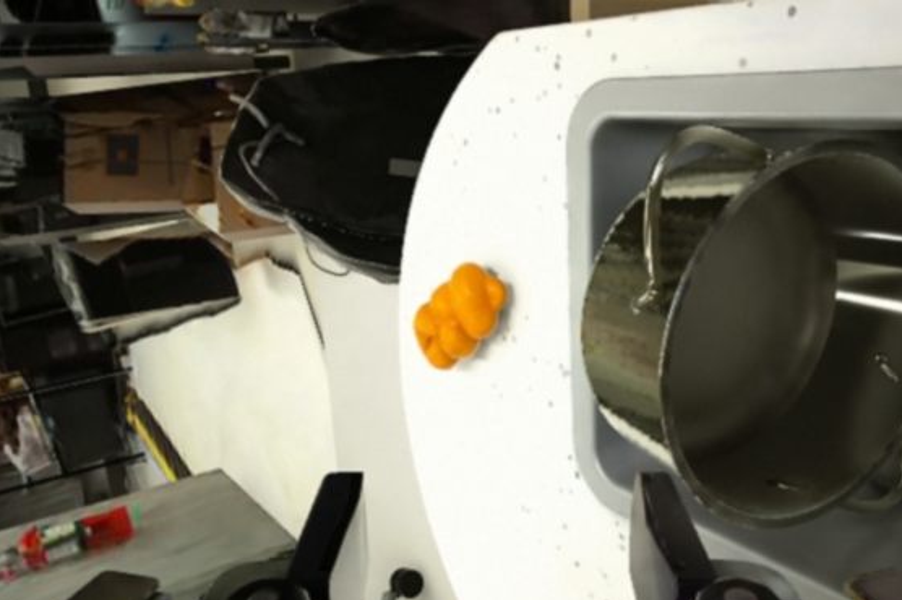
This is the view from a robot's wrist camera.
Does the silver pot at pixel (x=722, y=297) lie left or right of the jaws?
right

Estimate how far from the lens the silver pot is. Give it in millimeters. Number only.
335

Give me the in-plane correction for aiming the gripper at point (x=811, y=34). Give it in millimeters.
96 right and 89 up

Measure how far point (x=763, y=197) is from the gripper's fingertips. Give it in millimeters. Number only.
216

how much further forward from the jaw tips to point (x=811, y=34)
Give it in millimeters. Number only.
128

